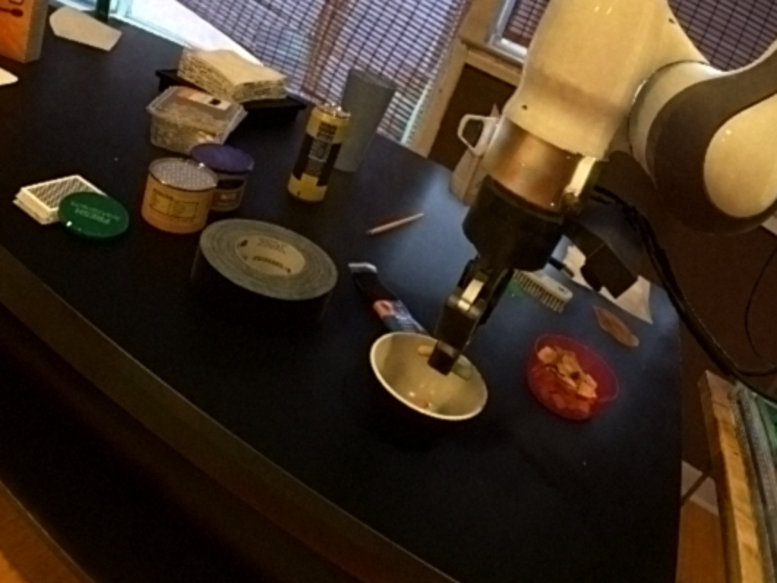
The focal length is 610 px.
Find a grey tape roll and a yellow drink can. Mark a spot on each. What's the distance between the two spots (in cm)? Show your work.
Grey tape roll: at (246, 284), depth ≈ 59.9 cm
Yellow drink can: at (315, 158), depth ≈ 88.3 cm
Difference across the image ≈ 19.1 cm
Depth difference = 88.3 − 59.9 = 28.4 cm
Straight-line distance = √(difference across the image² + depth difference²) = √(19.1² + 28.4²) = 34.2 cm
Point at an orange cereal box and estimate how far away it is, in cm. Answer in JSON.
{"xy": [18, 21], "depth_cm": 106.1}
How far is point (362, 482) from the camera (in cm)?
49.3
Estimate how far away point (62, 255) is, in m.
0.622
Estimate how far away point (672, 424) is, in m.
0.718
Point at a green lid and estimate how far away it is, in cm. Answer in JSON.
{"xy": [94, 224], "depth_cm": 67.3}
